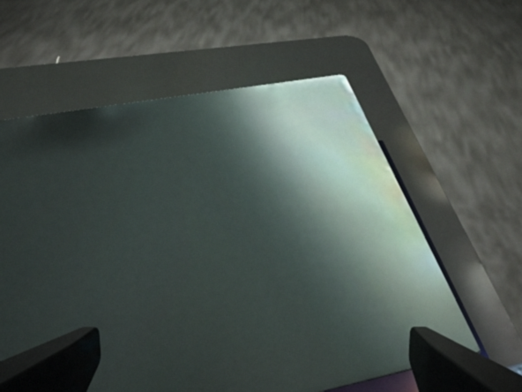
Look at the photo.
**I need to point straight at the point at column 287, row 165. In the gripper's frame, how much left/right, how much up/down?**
Right 1 cm / up 3 cm.

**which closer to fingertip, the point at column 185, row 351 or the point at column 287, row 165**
The point at column 185, row 351.

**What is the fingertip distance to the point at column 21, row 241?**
Around 21 cm.

